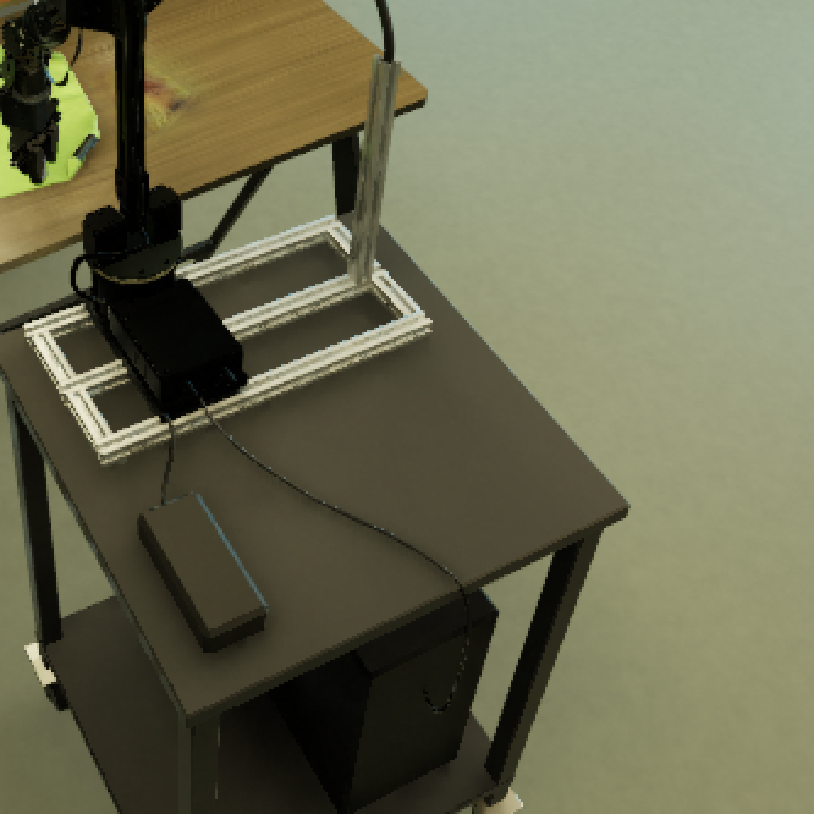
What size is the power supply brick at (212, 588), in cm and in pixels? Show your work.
Real size: about 14.0 cm
Opposite edges: (164, 503), (241, 639)
Size in pixels = sqrt((241 - 164)^2 + (639 - 503)^2) = 156 px
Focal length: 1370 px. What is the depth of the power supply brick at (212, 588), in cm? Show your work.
Depth = focal length * real size / size in pixels = 1370 * 14.0 / 156 = 122.9 cm
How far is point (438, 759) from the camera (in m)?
1.653
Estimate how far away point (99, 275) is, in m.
1.344
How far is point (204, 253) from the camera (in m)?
2.389
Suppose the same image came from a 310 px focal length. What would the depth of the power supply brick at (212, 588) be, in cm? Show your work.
Depth = focal length * real size / size in pixels = 310 * 14.0 / 156 = 27.8 cm
